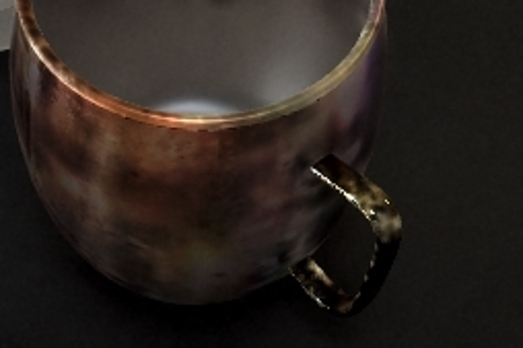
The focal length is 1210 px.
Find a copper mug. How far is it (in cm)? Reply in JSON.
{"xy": [239, 153], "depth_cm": 26.5}
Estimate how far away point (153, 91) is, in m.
0.377
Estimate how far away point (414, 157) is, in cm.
37.2
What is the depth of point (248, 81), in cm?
37.3
